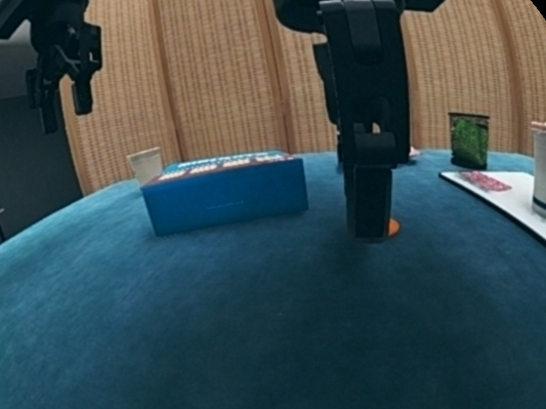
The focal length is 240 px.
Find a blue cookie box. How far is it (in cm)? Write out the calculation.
Pixel: (175, 210)
Endpoints: (145, 204), (305, 175)
Size in pixels = sqrt((305 - 145)**2 + (204 - 175)**2) = 163 px
True size ~ 16.3 cm
Distance = focal length * true size / size in pixels = 240 * 16.3 / 163 = 24.0 cm
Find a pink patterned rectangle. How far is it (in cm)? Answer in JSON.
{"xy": [477, 179], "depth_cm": 23.5}
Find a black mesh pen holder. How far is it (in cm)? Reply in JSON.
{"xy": [480, 168], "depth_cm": 29.3}
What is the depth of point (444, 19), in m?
0.48
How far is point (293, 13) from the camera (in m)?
0.09
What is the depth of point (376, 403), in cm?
6.5
